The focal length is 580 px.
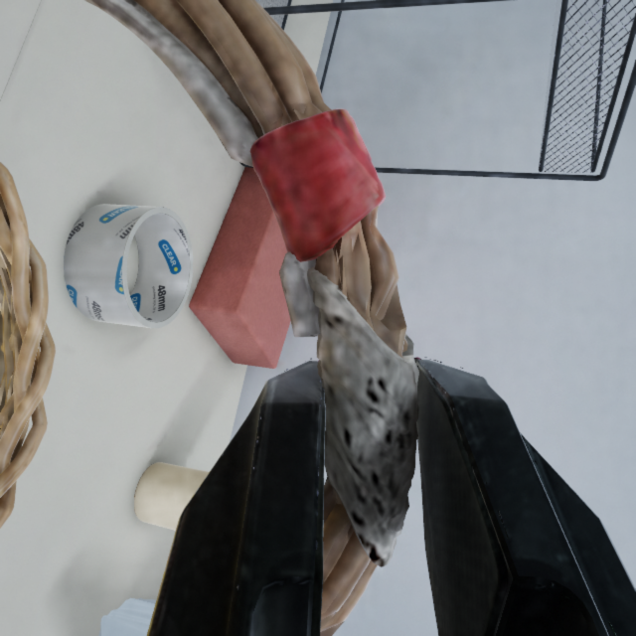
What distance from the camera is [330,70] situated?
0.802 meters

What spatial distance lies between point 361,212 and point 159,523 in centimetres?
47.2

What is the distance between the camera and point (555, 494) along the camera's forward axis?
0.067m

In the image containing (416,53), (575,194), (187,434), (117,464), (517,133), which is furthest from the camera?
(416,53)

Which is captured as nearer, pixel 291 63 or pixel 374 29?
pixel 291 63

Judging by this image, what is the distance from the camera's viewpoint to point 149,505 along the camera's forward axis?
19.02 inches

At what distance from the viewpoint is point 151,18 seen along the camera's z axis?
3.41 inches

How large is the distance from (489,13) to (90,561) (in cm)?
77.5

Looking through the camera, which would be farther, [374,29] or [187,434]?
[374,29]

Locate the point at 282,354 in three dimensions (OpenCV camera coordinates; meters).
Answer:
(-0.042, 0.043, 0.693)

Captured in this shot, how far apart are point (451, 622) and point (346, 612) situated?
32 mm

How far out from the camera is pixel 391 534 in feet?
0.284

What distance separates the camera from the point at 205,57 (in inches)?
3.32

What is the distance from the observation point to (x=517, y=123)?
27.52 inches

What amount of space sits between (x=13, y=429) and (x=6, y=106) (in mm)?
216

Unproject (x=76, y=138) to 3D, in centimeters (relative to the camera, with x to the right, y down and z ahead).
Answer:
(-16.1, -11.9, 38.5)

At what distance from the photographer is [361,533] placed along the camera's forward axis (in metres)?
0.084
